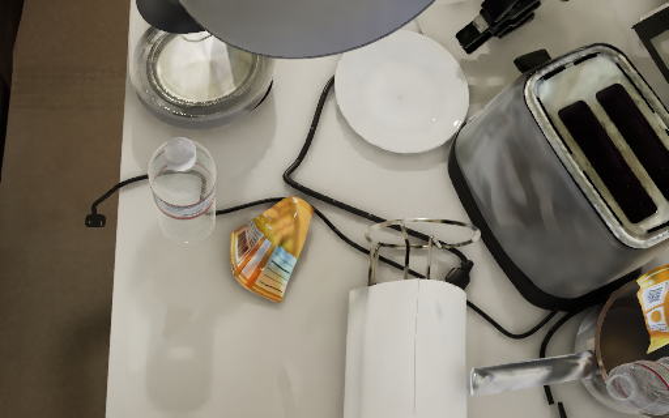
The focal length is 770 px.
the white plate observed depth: 96.7 cm
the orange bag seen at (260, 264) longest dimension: 11.0 cm
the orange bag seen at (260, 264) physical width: 7.5 cm
